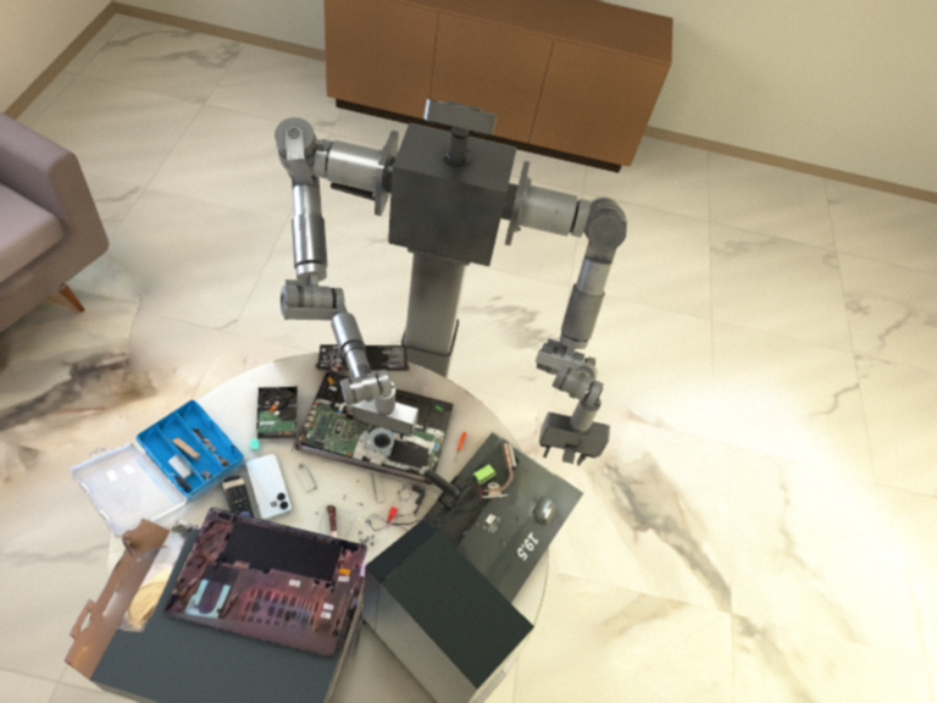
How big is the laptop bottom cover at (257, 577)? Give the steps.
Actual size ≈ 35.9 cm
Opposite edges: (186, 560), (350, 601)
Size in pixels = √((350 − 186)² + (601 − 560)²) = 169 px
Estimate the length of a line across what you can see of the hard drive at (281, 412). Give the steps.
Actual size ≈ 10.1 cm
Opposite edges: (257, 412), (297, 412)
Size in pixels = 297 − 257 = 40 px
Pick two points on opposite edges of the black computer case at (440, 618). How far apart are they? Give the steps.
Actual size ≈ 30.2 cm
Opposite edges: (378, 555), (496, 675)
Size in pixels = √((496 − 378)² + (675 − 555)²) = 168 px
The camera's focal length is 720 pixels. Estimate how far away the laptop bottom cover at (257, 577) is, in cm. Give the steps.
Distance = focal length × actual size / size in pixels = 720 × 35.9 / 169 = 152.9 cm
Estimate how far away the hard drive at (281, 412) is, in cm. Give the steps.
Distance = focal length × actual size / size in pixels = 720 × 10.1 / 40 = 181.8 cm
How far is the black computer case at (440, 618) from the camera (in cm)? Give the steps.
Distance = focal length × actual size / size in pixels = 720 × 30.2 / 168 = 129.4 cm
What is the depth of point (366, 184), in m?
1.764
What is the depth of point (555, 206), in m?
1.734
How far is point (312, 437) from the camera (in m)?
1.857
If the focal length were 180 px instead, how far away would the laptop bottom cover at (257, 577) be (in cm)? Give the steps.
Distance = focal length × actual size / size in pixels = 180 × 35.9 / 169 = 38.2 cm
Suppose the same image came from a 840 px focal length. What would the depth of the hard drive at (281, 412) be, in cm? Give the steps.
Distance = focal length × actual size / size in pixels = 840 × 10.1 / 40 = 212.1 cm
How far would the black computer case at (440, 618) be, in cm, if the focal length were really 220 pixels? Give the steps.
Distance = focal length × actual size / size in pixels = 220 × 30.2 / 168 = 39.5 cm
